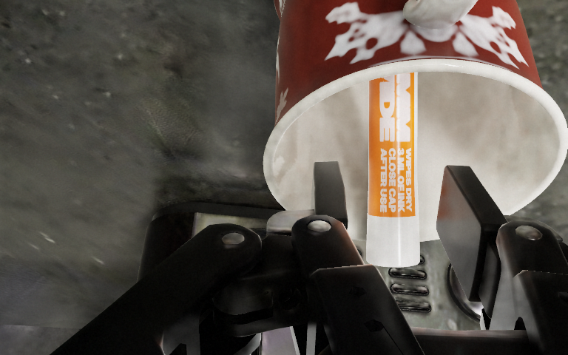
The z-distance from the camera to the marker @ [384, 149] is 0.200m.
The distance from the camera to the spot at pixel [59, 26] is 0.259m.
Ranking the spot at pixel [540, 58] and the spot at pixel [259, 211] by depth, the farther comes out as the spot at pixel [259, 211].
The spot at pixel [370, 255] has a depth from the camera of 0.207m.
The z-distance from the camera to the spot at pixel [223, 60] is 0.273m.
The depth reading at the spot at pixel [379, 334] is 0.087m.
